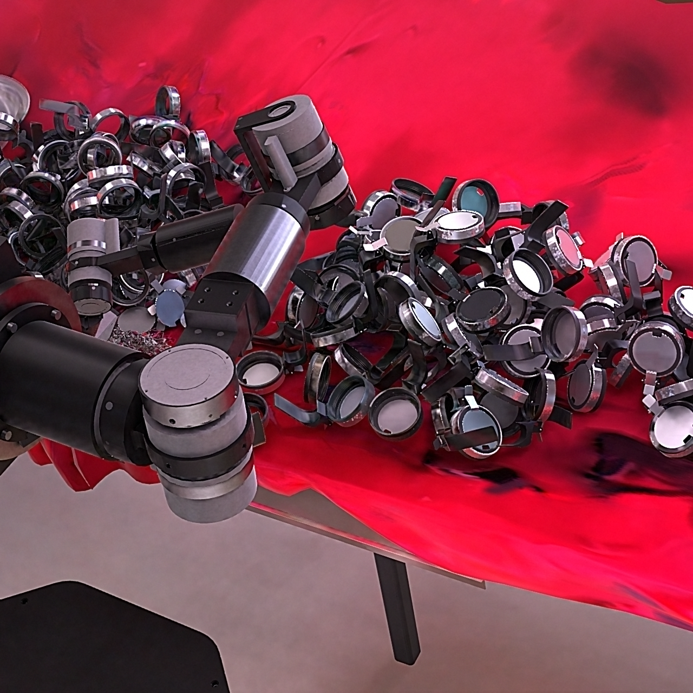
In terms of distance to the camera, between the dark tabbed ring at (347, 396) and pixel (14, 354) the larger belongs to the dark tabbed ring at (347, 396).
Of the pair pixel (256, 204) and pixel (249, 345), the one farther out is pixel (249, 345).
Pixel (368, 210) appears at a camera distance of 2.15 m.
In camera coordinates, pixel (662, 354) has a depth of 1.83 m.
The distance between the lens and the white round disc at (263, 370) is 2.05 m.
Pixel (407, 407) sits 1.90 m from the camera.
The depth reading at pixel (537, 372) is 1.88 m.
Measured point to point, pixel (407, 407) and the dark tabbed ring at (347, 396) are 0.10 m apart.
